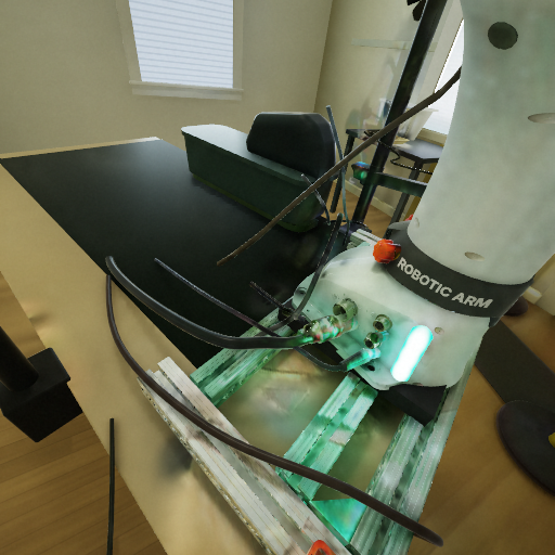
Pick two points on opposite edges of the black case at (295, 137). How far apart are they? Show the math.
True size ≈ 18.6 cm
Edges: (253, 120), (335, 153)
Size in the image = √((335 - 253)² + (153 - 120)²) = 88 px
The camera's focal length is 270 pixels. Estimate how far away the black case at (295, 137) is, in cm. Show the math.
Depth = focal length × true size / size in the image = 270 × 18.6 / 88 = 57.1 cm
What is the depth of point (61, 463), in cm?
87.4
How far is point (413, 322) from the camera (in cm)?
25.9
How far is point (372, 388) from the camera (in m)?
0.309
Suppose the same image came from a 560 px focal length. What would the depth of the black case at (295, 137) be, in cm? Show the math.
Depth = focal length × true size / size in the image = 560 × 18.6 / 88 = 118.4 cm
